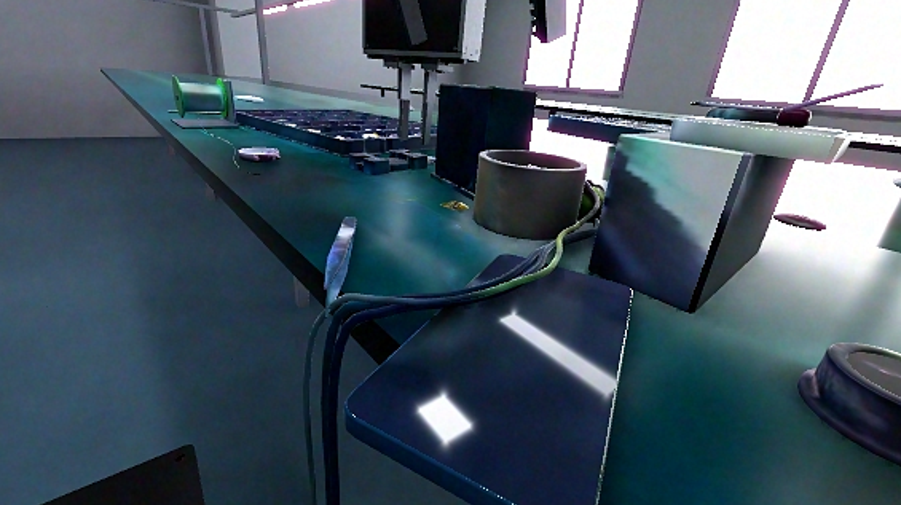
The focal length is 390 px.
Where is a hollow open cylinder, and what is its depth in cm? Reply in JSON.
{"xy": [527, 191], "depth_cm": 27.9}
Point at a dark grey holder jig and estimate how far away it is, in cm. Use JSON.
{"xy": [399, 156], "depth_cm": 50.4}
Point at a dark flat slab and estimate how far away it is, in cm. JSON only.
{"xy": [477, 387], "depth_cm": 13.3}
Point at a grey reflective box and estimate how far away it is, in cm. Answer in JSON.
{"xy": [718, 195], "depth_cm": 18.6}
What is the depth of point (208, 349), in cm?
124.3
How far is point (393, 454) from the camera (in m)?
0.113
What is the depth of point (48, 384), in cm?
106.5
